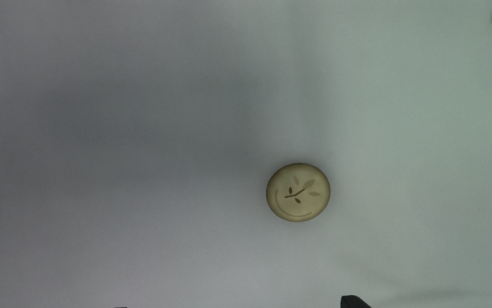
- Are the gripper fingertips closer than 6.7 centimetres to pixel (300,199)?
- No.
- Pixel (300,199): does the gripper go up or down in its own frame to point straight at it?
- Down.
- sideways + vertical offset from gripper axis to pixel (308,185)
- Right: 2.9 centimetres; down: 2.9 centimetres.
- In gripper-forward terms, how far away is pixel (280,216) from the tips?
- ~10.9 centimetres.
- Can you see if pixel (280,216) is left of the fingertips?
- No.
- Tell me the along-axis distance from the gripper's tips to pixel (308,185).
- ~10.9 centimetres.
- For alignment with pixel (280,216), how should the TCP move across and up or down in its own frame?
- Right: 1.9 centimetres; down: 4.3 centimetres.
